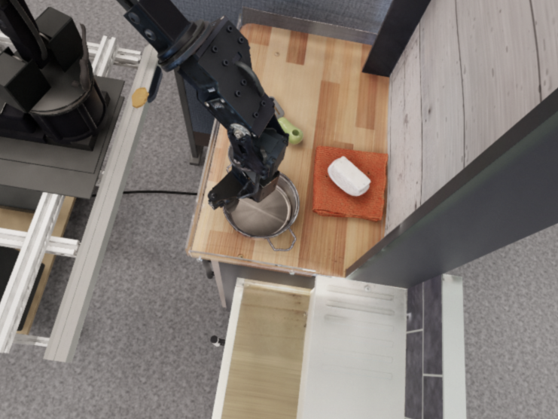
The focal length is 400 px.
Seen from the camera, of the spot at (208, 25) and the spot at (108, 383) the further one is the spot at (108, 383).
Between the spot at (76, 416) and the spot at (353, 44), the one lying at greater depth is the spot at (76, 416).
Judging by eye, the spot at (544, 362) is 111.0 centimeters from the camera.
A string stretched from the spot at (108, 383) to the spot at (492, 364) would measure 100.7 centimeters.
The distance from the camera to the spot at (165, 179) is 119.1 centimeters.
The camera's distance to the spot at (492, 364) comes out to 109.4 centimeters.
The spot at (208, 25) and the spot at (76, 416) are 100.8 centimeters apart.
Taking depth into account, the spot at (165, 179) and the spot at (353, 44) are 72.2 centimeters apart.
